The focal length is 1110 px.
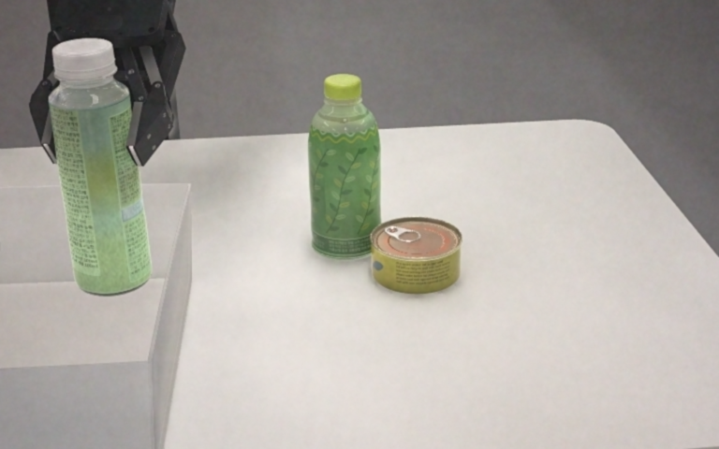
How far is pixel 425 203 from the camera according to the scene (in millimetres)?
1043

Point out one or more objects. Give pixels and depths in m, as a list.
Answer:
- round can (424, 248): 0.898 m
- green bottle (342, 163): 0.899 m

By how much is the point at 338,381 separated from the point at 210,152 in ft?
1.458

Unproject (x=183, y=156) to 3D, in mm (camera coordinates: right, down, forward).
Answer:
(-182, -70, 1153)

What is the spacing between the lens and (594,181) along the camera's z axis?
1080 mm

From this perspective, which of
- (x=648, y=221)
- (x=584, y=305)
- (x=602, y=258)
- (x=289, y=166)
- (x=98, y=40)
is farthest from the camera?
(x=289, y=166)

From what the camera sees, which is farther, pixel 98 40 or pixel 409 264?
pixel 409 264

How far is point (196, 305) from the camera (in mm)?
882

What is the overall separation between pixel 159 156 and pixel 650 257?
0.510 metres

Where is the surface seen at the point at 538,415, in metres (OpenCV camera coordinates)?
(0.120, 0.128, 0.745)

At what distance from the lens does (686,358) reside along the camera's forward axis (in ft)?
2.634

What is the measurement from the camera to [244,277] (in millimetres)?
921

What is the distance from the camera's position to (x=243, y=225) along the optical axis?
3.303ft

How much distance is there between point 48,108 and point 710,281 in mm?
532

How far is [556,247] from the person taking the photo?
0.960m

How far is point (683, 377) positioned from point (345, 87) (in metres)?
0.339

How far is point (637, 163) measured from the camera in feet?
3.669

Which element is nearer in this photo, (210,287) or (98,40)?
(98,40)
